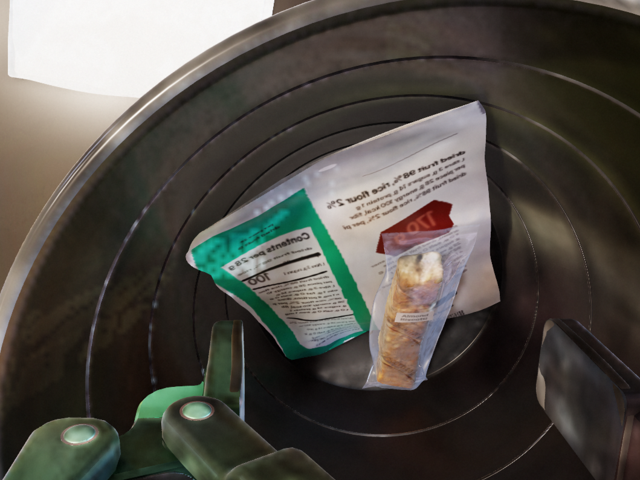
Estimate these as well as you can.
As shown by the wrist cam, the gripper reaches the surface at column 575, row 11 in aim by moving up.
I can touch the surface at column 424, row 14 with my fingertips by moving 0.5 inches to the right, 3.0 inches up and 1.5 inches forward.
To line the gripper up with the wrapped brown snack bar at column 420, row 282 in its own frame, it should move 2.1 inches to the right and 2.2 inches down.
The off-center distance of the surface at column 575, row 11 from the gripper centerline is 1.9 inches to the right.
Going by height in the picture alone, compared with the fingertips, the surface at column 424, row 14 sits higher.
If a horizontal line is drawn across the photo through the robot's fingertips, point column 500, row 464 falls below it.
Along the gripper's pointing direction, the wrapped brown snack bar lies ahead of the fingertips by 7.1 inches.
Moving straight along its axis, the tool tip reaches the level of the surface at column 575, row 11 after 1.2 inches.
